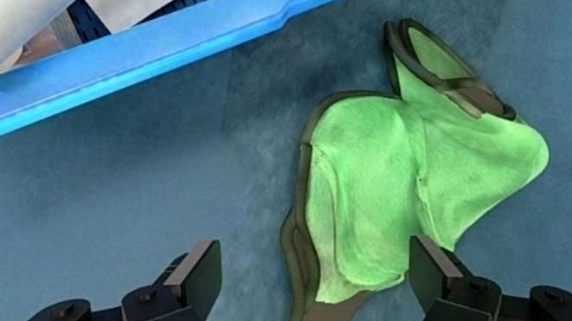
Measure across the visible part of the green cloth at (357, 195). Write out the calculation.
Actual size ≈ 20.5 cm
Edge pixels: (286, 263), (481, 79)
Size in pixels = √((481 - 286)² + (263 - 79)²) = 268 px
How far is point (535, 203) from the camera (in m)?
0.303
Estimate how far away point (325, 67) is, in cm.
27.1
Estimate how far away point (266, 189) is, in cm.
25.8
